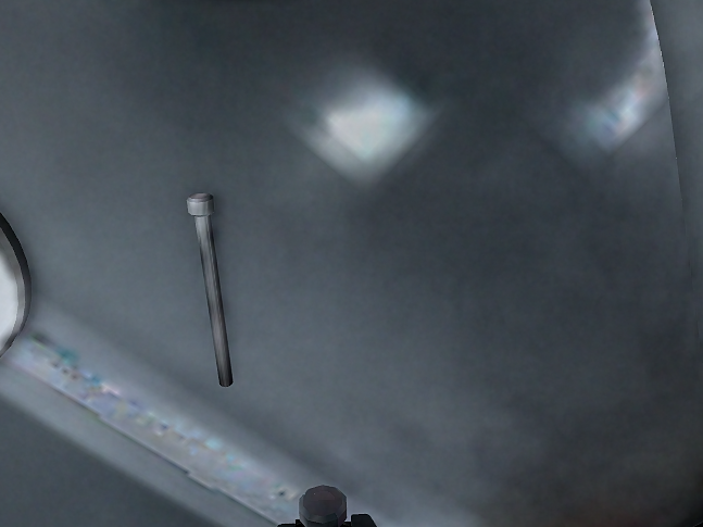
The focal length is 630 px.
(1) Can you tell how far the metal fastener at (200,208) is from the camera (meters)? Roughly is fine.
Solution: approximately 0.10 m
(2) Need depth of the spot at pixel (439,338) from the camera. [meters] Roughly is fine.
Solution: approximately 0.11 m
(3) In this picture, how far from the camera is the spot at pixel (471,359) (meters)? Roughly is fine.
Solution: approximately 0.12 m
(4) The spot at pixel (401,291) is how far from the metal fastener at (200,208) (meters)? Roughly is fine.
Solution: approximately 0.04 m
(5) Where along the depth axis is the spot at pixel (329,325), counting from the camera (meters)? Roughly is fine.
Solution: approximately 0.11 m
(6) Guess how far the spot at pixel (532,122) is from the lens. [meters] Roughly is fine.
Solution: approximately 0.10 m
